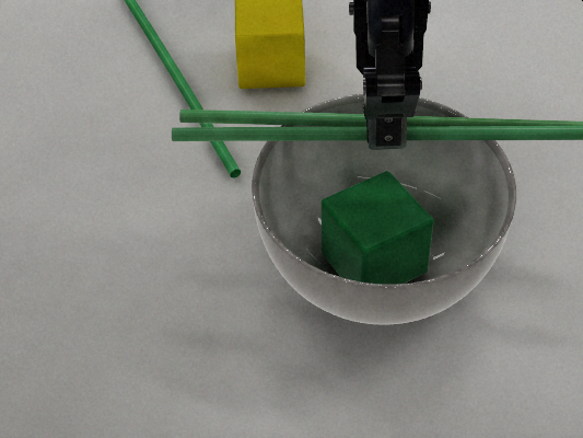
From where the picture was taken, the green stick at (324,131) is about 24.0 inches away.
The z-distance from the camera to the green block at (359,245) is 24.2 inches.
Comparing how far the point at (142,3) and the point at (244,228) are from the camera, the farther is the point at (142,3).
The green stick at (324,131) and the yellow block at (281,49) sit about 7.0 inches from each other.
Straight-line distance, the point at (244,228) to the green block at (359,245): 4.5 inches.
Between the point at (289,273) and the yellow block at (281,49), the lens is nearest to the point at (289,273).
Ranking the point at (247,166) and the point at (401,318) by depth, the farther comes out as the point at (247,166).
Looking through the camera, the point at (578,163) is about 29.1 inches away.
